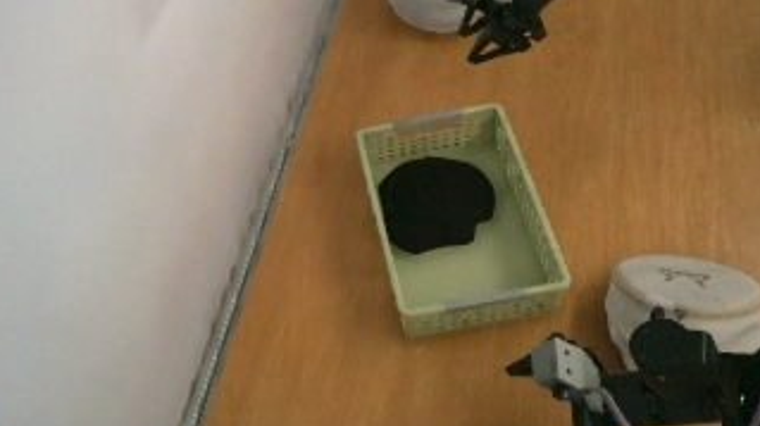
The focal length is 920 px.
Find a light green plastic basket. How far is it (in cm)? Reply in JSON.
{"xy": [477, 298], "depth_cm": 109.7}
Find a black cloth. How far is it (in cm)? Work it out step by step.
Position in the image: (444, 189)
Endpoints: (383, 213), (495, 190)
Size in pixels = sqrt((495 - 383)^2 + (213 - 190)^2) = 114 px
Actual size ≈ 15.5 cm
Distance = focal length * actual size / size in pixels = 920 * 15.5 / 114 = 125.1 cm
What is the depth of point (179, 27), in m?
1.018
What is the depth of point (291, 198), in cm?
133.4
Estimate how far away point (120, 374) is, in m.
0.975
